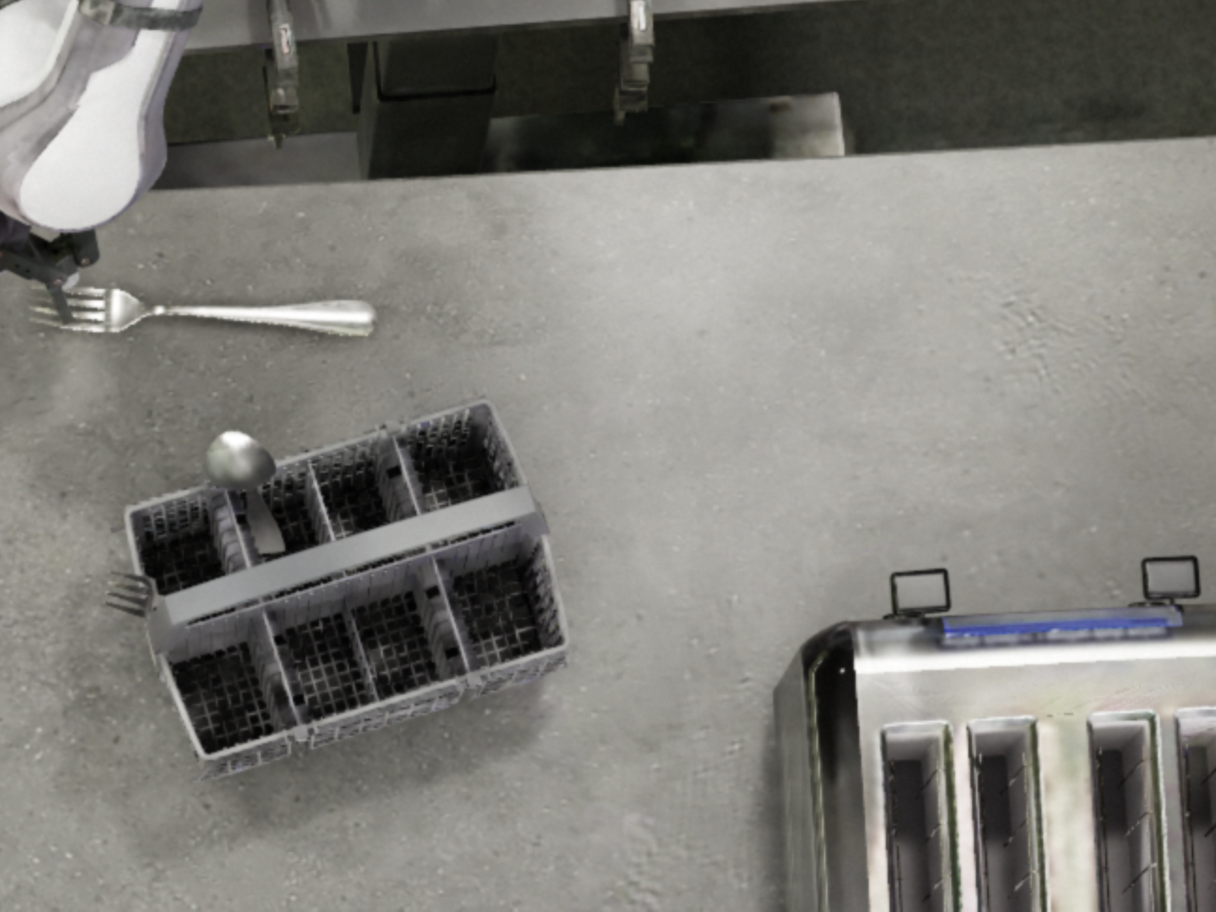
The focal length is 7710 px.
The real-world width of the grey cutlery basket @ (211, 503) is close to 0.16 m.
Taking its longest dimension, the grey cutlery basket @ (211, 503) measures about 0.23 m.
The 3D distance between the utensil @ (235, 456) and the silver fork @ (331, 314) comes to 0.20 m.
